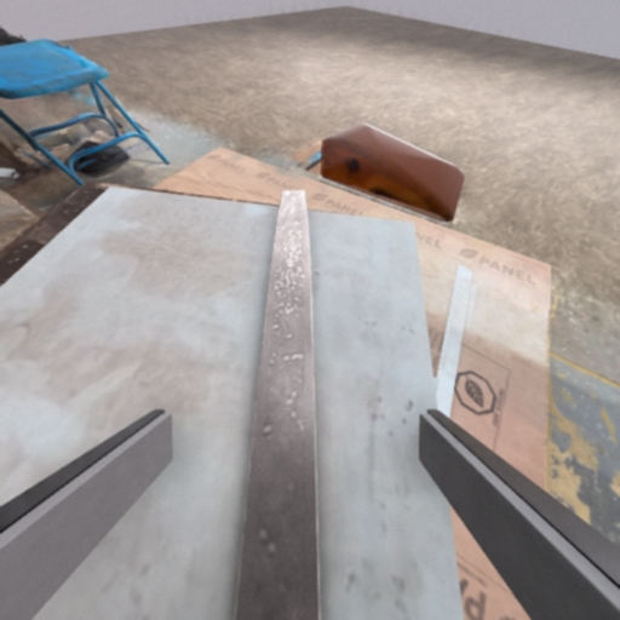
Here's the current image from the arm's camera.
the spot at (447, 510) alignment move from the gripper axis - 6.1 cm to the right / 3.5 cm down.
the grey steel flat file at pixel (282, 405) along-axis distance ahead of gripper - 1.9 cm.
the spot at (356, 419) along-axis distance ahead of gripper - 2.1 cm.
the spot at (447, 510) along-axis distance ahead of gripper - 0.6 cm.
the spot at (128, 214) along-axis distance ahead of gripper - 8.9 cm.
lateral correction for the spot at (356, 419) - Right.
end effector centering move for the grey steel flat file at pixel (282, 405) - 0.7 cm to the left / 0.1 cm up.
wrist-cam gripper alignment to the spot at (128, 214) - 14.2 cm to the left / 12.1 cm up.
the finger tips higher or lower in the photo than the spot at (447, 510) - Higher.
